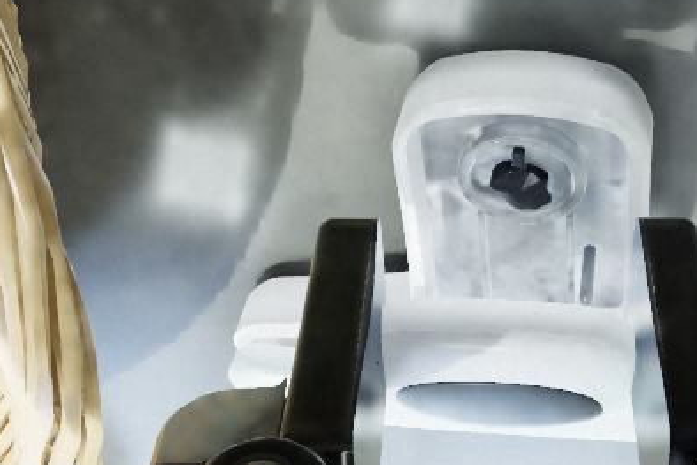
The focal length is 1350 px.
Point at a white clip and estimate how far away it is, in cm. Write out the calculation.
Location: (533, 191)
Opposite edges: (506, 432), (527, 51)
Size in pixels = √((527 − 506)² + (432 − 51)²) = 382 px
Physical size ≈ 4.6 cm
Distance = focal length × physical size / size in pixels = 1350 × 4.6 / 382 = 16.3 cm
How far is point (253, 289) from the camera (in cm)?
21.1
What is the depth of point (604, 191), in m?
0.176
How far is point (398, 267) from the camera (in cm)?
20.4
